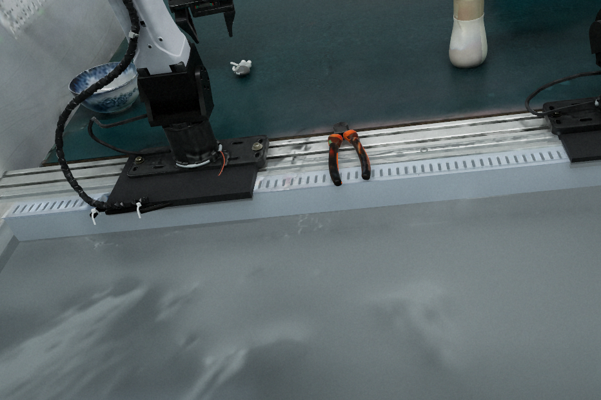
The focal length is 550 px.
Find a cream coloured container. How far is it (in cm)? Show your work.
Pixel: (469, 28)
Opposite edges: (451, 34), (485, 34)
Span in the image = 485 - 451 = 34 px
True span ≈ 5.4 cm
Depth = focal length × true span / span in the image = 550 × 5.4 / 34 = 87.4 cm
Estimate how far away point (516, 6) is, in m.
1.065
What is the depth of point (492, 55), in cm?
93.8
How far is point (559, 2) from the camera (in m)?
1.050
